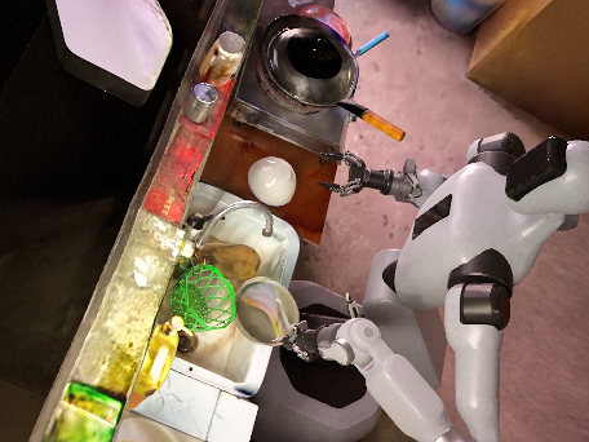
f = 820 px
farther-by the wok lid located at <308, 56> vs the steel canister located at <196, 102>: 0.50m
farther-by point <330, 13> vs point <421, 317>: 0.51m
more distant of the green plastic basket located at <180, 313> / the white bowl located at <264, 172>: the white bowl
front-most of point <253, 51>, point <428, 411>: point <428, 411>
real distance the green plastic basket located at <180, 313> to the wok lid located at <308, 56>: 0.85m
